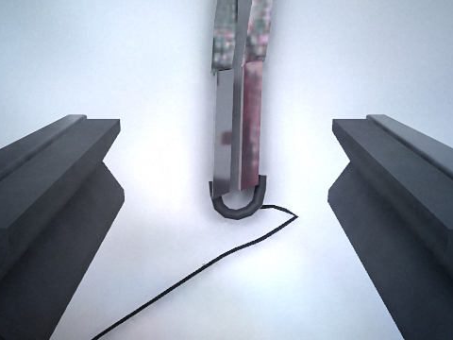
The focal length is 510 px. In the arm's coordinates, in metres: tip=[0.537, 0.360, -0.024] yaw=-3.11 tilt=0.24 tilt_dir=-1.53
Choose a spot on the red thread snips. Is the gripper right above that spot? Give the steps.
Red thread snips: at (250, 148)
Where the gripper would land: (225, 152)
Gap right in the picture ≈ 0.008 m
Gap up in the picture ≈ 0.001 m
Picture right, in the arm's axes = (cos(yaw), sin(yaw)) = (cos(-3.11), sin(-3.11)) = (-1.000, -0.032)
Picture up, in the arm's axes = (-sin(yaw), cos(yaw)) = (0.032, -1.000)
Move = gap right × picture right + gap up × picture up = 0.008 × (-1.000, -0.032) + 0.001 × (0.032, -1.000) = (-0.008, -0.001) m
New position = tip + move = (0.537, 0.360) + (-0.008, -0.001) = (0.529, 0.359) m
Distance to move = √((-0.008)² + (-0.001)²) = 0.008 m
Lined up (within 0.02 m)? 0.008 < 0.02, so yes
